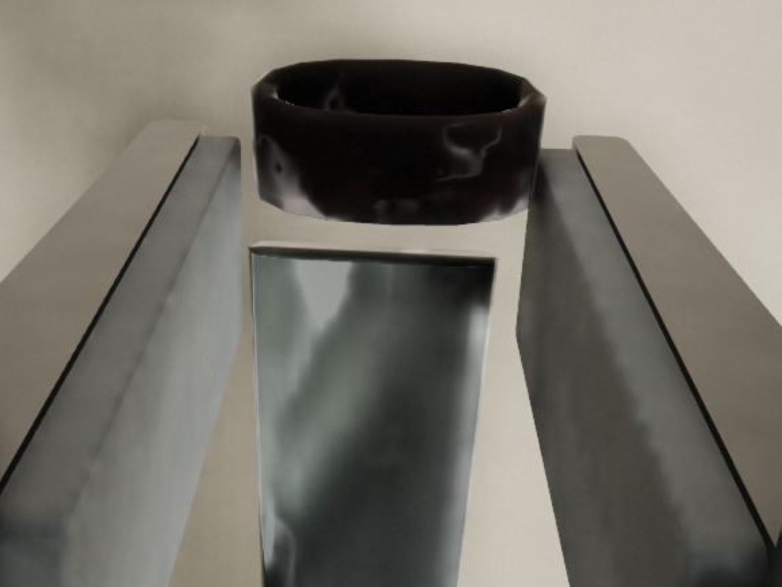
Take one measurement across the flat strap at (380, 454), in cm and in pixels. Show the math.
True span ~ 2.1 cm
Opposite edges: (257, 454), (474, 454)
Apparent span = 474 - 257 = 217 px
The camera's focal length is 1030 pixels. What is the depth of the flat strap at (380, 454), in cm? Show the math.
Depth = focal length * true span / apparent span = 1030 * 2.1 / 217 = 10.0 cm
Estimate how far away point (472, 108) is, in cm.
8.2
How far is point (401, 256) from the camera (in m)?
0.09
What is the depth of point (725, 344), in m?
0.05
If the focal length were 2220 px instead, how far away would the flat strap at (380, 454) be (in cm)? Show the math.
Depth = focal length * true span / apparent span = 2220 * 2.1 / 217 = 21.5 cm
